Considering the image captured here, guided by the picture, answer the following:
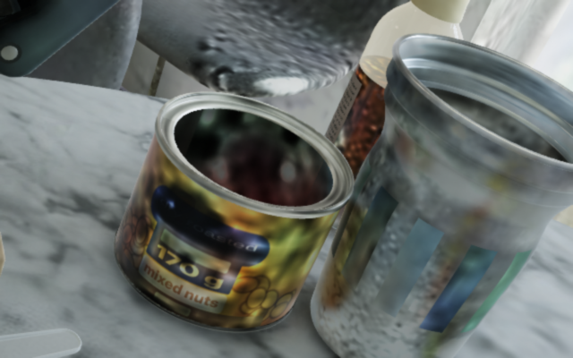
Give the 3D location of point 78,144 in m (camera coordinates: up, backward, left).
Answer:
(0.017, -0.454, 0.101)

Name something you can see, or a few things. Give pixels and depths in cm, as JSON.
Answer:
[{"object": "grey cup", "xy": [470, 189], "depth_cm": 33.4}, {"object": "can", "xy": [211, 155], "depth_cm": 42.7}]

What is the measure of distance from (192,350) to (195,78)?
3.221 ft

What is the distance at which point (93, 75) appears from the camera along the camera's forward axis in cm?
80.4

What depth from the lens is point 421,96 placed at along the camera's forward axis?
1.091 ft

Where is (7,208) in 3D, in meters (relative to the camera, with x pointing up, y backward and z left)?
(-0.013, -0.392, 0.116)

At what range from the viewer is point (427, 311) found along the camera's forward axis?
1.194 feet

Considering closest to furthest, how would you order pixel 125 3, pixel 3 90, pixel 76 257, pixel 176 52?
pixel 76 257 → pixel 3 90 → pixel 125 3 → pixel 176 52

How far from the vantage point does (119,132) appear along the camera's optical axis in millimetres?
479

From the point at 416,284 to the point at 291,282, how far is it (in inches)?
2.05

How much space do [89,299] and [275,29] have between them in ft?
3.99

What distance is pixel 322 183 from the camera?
1.349 feet

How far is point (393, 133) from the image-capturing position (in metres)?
0.35

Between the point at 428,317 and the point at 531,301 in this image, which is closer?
the point at 428,317

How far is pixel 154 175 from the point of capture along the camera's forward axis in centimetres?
36.5

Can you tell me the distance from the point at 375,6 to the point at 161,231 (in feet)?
4.05

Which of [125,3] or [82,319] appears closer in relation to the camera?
[82,319]

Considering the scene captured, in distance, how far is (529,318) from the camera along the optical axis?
475 mm
